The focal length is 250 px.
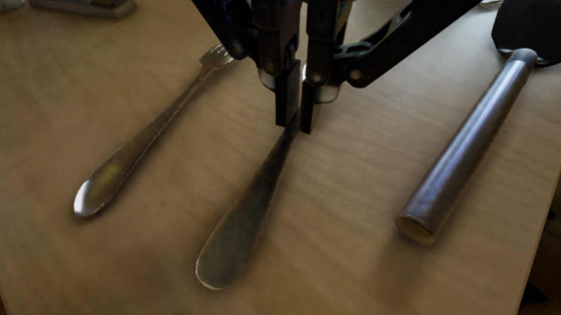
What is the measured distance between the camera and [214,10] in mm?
120

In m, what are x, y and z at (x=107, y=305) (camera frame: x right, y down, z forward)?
(-0.082, 0.071, 0.122)

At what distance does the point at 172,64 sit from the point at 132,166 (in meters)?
0.13

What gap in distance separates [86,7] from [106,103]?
0.19 m

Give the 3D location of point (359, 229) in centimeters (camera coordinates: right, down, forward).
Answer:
(4.5, 4.0, 14.1)

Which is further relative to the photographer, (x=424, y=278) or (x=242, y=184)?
(x=242, y=184)

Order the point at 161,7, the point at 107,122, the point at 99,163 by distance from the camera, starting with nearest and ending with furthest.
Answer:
the point at 99,163
the point at 107,122
the point at 161,7

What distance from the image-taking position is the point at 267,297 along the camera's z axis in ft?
0.40

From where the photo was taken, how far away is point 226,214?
128 mm

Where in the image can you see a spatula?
(545, 26)

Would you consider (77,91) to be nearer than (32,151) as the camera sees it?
No

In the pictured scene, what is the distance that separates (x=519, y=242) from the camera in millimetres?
133

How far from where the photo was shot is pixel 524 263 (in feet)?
0.42

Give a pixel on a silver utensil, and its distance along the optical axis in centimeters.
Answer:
[105, 181], 15.7 centimeters

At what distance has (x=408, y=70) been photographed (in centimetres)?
23.1

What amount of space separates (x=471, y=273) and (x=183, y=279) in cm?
14.5

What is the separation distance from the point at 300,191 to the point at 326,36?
0.09 m

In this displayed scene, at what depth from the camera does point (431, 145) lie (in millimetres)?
176

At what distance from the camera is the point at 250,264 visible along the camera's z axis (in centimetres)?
13.1
